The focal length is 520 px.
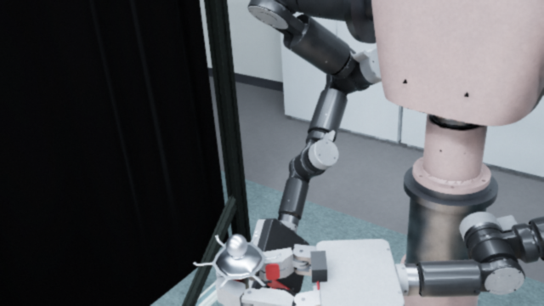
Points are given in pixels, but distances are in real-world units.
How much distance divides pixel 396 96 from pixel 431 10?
15.6 cm

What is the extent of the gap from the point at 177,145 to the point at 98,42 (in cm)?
56.8

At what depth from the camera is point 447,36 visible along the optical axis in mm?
747

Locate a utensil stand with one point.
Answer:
[242,254]

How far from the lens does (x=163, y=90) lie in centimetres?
201.3

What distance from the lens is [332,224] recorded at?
2.62 m

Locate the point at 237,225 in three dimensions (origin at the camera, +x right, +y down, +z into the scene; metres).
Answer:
(-0.148, 0.313, 2.225)

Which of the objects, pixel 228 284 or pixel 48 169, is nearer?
pixel 228 284

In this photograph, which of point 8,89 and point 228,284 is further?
point 8,89

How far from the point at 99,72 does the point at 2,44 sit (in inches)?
12.99

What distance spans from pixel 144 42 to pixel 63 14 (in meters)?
0.34

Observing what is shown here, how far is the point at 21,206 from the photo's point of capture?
64.82 inches

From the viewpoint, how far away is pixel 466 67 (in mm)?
747

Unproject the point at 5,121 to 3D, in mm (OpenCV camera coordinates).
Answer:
(-792, -92, 1534)

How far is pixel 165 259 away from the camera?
2.21 meters

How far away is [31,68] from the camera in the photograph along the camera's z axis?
1553 millimetres

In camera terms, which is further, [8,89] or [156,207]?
[156,207]

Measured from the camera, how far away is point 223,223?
2.14 meters
